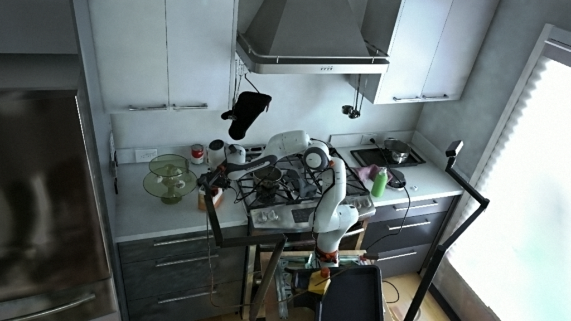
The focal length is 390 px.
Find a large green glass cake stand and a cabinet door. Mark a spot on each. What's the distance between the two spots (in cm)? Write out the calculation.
Large green glass cake stand: at (154, 188), depth ≈ 206.2 cm
Cabinet door: at (210, 42), depth ≈ 183.4 cm
Gap across the image ≈ 78.1 cm
Depth gap = 206.2 - 183.4 = 22.8 cm
Total distance = √(gap across the image² + depth gap²) = √(78.1² + 22.8²) = 81.4 cm
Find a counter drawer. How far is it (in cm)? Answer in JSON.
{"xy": [152, 280], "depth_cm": 215.4}
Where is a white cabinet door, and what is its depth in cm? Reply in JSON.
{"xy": [459, 42], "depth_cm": 232.1}
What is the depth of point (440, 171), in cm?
277.0
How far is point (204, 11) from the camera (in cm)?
175.1
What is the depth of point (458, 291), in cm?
276.4
